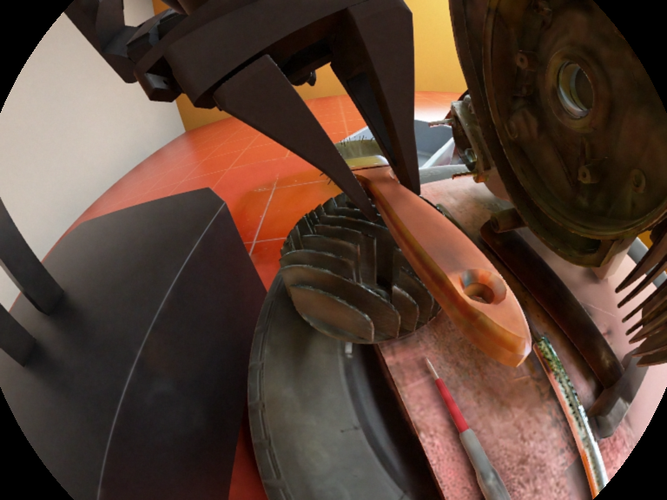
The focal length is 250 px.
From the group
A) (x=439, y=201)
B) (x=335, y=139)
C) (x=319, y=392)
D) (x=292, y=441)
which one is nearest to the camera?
(x=292, y=441)

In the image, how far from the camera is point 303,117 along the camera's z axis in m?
0.07

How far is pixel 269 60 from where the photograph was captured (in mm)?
51

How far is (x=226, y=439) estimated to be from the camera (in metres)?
0.23

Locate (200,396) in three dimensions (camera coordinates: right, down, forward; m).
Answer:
(-0.144, 0.158, 0.209)

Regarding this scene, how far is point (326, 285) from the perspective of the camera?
147 mm

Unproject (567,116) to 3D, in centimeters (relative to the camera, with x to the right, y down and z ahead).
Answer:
(13.9, -7.9, 8.5)

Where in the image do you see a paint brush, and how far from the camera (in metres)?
(472, 272), 0.051 metres

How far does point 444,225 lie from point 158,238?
0.33 meters

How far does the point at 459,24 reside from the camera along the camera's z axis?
134mm

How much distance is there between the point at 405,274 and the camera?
0.13 meters

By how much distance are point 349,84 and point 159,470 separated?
31.7 centimetres

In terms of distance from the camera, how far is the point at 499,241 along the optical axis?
19.0 centimetres

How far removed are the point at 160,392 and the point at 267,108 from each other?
23.4cm

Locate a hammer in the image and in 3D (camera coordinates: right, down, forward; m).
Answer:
(534, 279), at (0.162, 0.024, 0.154)

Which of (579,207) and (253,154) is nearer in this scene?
(579,207)

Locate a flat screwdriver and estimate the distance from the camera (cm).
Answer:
(558, 370), 10.1 cm

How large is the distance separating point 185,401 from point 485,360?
26.5 cm

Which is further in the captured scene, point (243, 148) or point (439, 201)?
point (243, 148)

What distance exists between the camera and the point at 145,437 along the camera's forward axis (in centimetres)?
12.1
